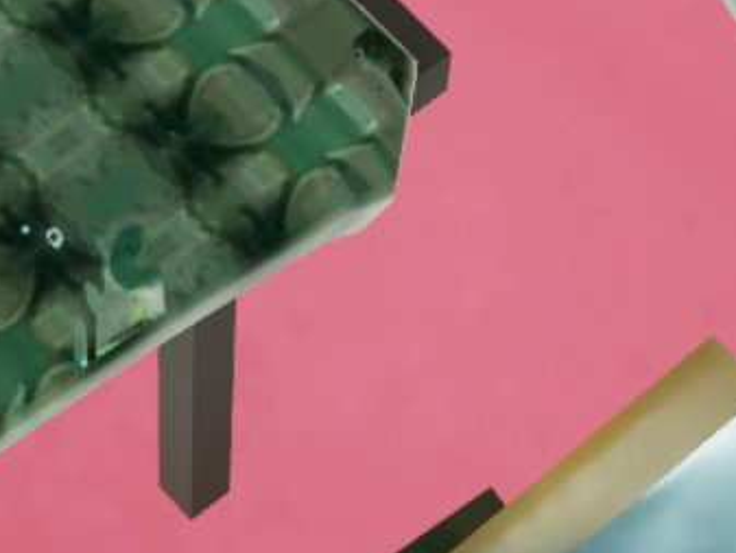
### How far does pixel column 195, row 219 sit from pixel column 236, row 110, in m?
about 0.08 m

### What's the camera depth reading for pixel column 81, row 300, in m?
about 2.38 m

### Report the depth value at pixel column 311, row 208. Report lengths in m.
about 2.42 m

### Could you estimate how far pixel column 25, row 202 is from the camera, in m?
about 2.40 m

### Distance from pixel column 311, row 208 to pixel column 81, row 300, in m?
about 0.15 m

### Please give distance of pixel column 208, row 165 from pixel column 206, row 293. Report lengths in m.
about 0.08 m

